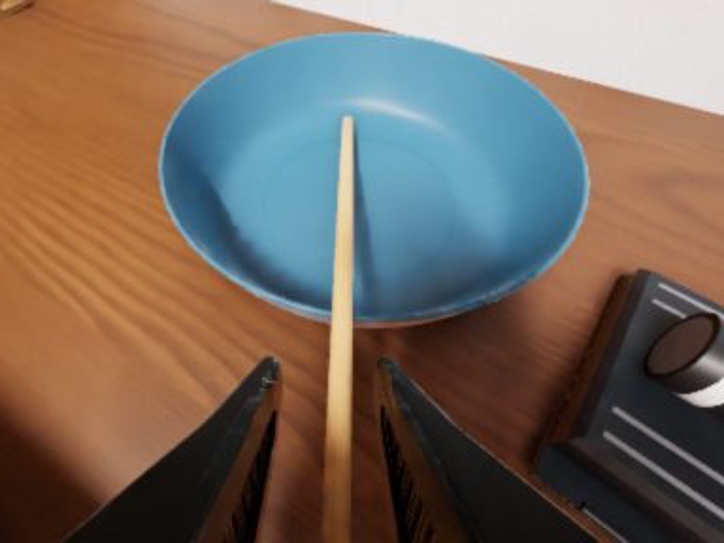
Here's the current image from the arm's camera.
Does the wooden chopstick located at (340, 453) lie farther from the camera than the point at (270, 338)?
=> no
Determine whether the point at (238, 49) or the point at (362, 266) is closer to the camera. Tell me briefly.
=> Should be the point at (362, 266).
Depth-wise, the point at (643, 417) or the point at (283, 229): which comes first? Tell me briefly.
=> The point at (643, 417) is closer.
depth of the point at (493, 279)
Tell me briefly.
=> Roughly 0.168 m.
